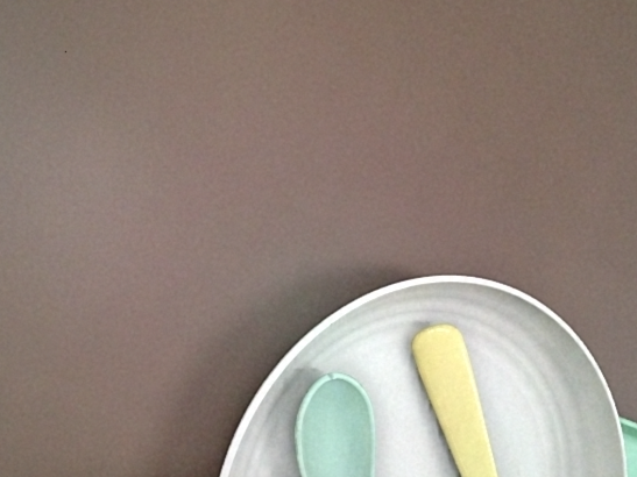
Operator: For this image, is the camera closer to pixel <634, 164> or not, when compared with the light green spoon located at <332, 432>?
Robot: No
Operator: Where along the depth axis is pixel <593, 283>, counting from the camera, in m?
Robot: 0.28m
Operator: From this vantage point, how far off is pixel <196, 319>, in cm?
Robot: 19cm
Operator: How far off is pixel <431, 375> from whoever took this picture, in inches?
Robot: 8in
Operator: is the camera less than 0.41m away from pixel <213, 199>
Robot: Yes
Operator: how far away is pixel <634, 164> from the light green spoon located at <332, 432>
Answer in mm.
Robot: 241mm
